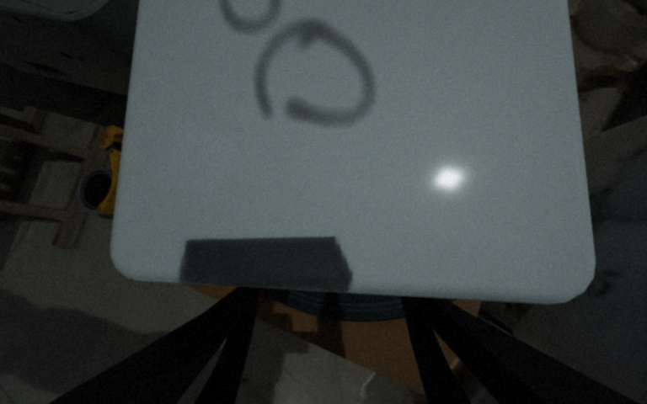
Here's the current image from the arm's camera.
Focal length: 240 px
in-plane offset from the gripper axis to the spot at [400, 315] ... 2.8 inches right / 4.2 inches down
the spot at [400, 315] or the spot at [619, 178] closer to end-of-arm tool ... the spot at [400, 315]
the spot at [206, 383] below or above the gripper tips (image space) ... below
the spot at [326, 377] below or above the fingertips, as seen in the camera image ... below
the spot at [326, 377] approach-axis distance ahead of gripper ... 6.4 inches
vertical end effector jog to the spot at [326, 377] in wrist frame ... 13.8 inches down
